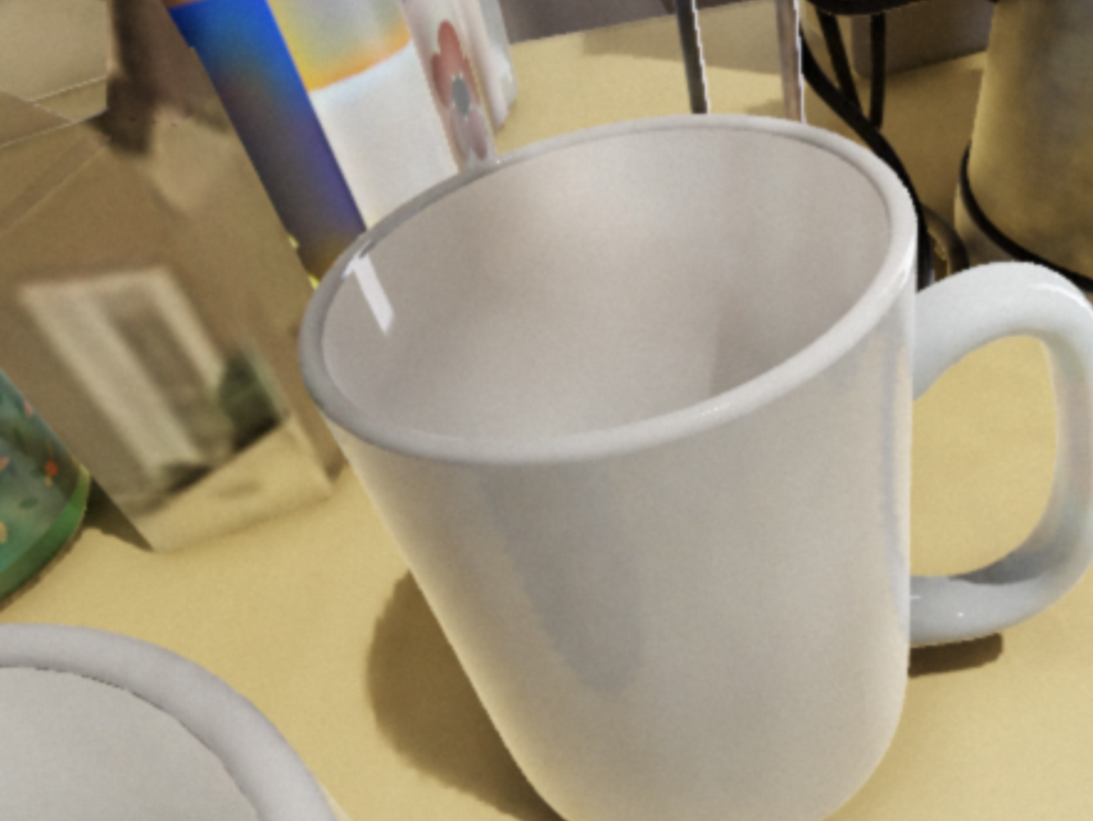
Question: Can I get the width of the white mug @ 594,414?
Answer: 9.8 centimeters.

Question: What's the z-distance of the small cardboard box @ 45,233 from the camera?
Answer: 19.6 centimeters.

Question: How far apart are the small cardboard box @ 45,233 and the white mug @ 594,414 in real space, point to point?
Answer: 13.5 centimeters.

